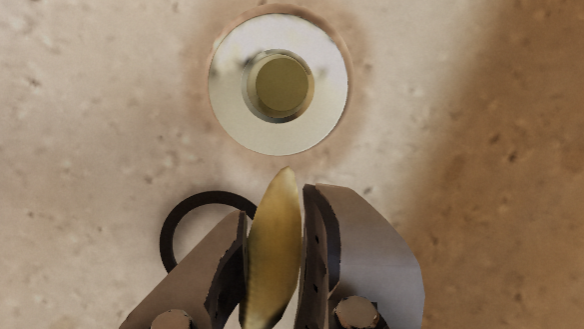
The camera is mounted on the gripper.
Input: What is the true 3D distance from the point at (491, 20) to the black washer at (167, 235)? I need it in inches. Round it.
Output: Approximately 6 inches
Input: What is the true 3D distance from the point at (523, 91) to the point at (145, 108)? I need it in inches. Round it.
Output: Approximately 6 inches
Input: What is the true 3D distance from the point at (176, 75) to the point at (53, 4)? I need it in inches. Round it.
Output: Approximately 2 inches
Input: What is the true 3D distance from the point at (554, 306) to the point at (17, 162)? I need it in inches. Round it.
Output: Approximately 9 inches
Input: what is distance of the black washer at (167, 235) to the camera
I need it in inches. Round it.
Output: Approximately 7 inches
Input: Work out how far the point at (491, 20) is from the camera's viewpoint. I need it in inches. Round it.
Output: Approximately 6 inches
